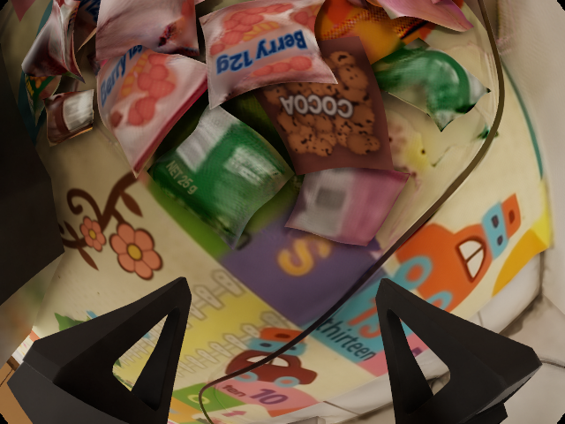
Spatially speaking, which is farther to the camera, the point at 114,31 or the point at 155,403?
the point at 114,31

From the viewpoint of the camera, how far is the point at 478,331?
0.05m

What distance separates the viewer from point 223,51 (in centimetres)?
13.1

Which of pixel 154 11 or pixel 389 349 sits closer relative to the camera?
pixel 389 349

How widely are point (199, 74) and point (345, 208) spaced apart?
148mm

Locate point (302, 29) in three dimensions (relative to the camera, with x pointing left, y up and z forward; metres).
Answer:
(-0.013, 0.117, 0.122)

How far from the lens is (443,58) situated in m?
0.12

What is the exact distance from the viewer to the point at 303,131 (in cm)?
15.3

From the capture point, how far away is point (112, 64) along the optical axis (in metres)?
0.13

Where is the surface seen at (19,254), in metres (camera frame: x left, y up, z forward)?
(0.250, -0.041, 0.125)

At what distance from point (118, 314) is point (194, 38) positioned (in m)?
0.19

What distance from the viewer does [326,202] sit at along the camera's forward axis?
0.589ft

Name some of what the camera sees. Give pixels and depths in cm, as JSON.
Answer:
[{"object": "brown biscuit packet", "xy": [333, 118], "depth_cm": 14.1}, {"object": "thin dark strip", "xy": [500, 73], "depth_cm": 11.4}, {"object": "pink packet", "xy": [249, 44], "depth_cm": 12.6}, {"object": "brown white packet", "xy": [68, 113], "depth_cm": 14.0}]

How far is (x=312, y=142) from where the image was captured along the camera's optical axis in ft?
0.52

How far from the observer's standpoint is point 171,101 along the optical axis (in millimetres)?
149

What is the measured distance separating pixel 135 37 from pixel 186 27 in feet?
0.14

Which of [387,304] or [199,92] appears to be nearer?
[387,304]

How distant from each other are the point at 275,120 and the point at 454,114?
0.13m
